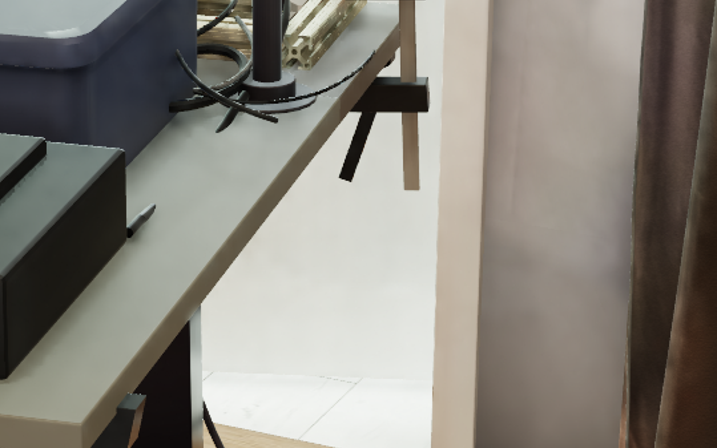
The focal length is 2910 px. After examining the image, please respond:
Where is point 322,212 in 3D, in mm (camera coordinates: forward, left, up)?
(4034, 50, 17)

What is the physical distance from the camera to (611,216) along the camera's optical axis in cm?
353.0

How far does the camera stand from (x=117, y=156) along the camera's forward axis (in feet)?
8.441

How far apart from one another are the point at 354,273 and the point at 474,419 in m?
0.446

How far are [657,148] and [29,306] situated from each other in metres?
1.255

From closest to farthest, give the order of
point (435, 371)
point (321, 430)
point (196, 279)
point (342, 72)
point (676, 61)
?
point (196, 279) → point (342, 72) → point (676, 61) → point (435, 371) → point (321, 430)

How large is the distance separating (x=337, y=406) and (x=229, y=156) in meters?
1.260

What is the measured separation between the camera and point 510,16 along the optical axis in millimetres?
3500

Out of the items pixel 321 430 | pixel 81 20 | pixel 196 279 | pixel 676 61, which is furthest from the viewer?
pixel 321 430

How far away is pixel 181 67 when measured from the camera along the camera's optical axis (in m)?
2.908

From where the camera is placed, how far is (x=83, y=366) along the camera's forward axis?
237.2 centimetres

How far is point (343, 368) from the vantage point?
411.8cm

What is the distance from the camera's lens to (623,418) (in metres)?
3.569

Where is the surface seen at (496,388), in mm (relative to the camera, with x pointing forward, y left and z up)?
(3667, -174, -208)

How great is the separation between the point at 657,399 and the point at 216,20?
0.829 m

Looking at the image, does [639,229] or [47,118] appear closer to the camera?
[47,118]

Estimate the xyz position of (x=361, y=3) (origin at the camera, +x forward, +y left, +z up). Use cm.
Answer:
(329.6, -0.3, 25.0)

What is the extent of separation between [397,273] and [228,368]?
282mm

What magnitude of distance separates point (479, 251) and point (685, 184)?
285 mm

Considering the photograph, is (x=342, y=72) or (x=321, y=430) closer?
(x=342, y=72)

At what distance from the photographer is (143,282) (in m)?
2.541

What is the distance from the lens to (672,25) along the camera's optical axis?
339.6 cm

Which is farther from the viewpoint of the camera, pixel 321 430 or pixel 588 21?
pixel 321 430
